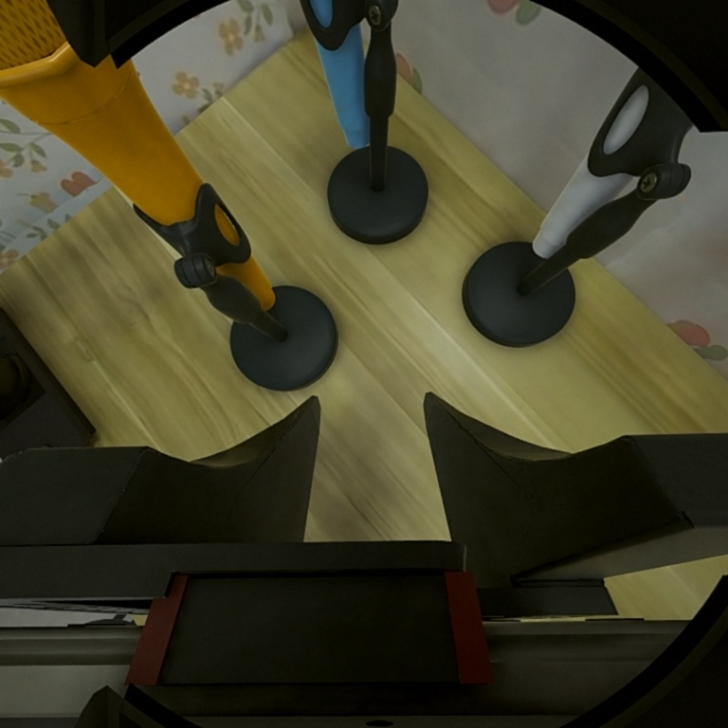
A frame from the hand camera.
The spot at pixel (134, 277) appears at a camera distance of 35.2cm.
From the lens, the spot at pixel (237, 360) is about 31.9cm away.
The scene depth at the spot at pixel (720, 560) is 29.6cm.
Comparing the spot at pixel (223, 300) and the spot at pixel (403, 299), the smaller distance from the camera belongs to the spot at pixel (223, 300).
Of the spot at pixel (137, 171) and the spot at pixel (373, 372), the one in front from the camera's view is the spot at pixel (137, 171).
The 3D distance between the spot at pixel (137, 171) and the spot at pixel (237, 360) comes to 20.9cm.
